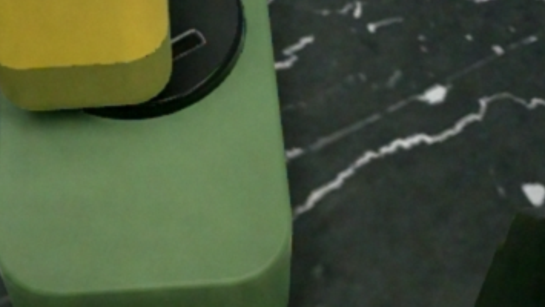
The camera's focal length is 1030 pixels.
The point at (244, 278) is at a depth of 149 millimetres.
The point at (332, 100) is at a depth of 200 millimetres.
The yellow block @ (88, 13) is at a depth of 137 millimetres.
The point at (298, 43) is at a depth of 206 millimetres.
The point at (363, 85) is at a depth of 202 millimetres.
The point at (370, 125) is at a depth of 197 millimetres.
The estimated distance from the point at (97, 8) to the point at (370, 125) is 75 millimetres.
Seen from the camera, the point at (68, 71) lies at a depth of 147 millimetres.
